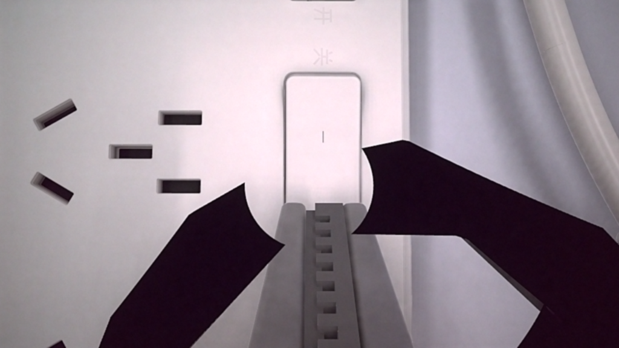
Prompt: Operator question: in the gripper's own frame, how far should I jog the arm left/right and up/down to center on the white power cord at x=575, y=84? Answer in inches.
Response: 1.9 inches to the right / 0.8 inches up

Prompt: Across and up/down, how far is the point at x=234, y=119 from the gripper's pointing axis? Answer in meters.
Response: 0.016 meters to the left / 0.015 meters up

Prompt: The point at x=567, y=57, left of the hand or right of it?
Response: right

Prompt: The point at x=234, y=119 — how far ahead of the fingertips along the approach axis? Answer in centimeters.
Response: 2.8 centimeters

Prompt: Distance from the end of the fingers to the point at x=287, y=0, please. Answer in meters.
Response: 0.053 meters

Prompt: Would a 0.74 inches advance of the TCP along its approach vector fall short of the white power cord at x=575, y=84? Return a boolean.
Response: true

